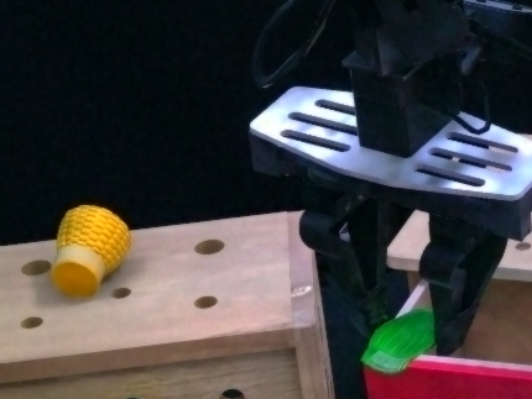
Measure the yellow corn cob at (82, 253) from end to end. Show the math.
True size ~ 5.0 cm
Endpoints: (59, 288), (111, 211)
Size in pixels = sqrt((111 - 59)**2 + (288 - 211)**2) = 93 px
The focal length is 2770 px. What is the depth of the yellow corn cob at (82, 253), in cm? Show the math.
Depth = focal length * true size / size in pixels = 2770 * 5.0 / 93 = 148.9 cm
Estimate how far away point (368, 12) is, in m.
1.244
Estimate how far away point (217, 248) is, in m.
1.516
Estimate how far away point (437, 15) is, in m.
1.242
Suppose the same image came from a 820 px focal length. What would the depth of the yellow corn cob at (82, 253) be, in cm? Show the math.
Depth = focal length * true size / size in pixels = 820 * 5.0 / 93 = 44.1 cm
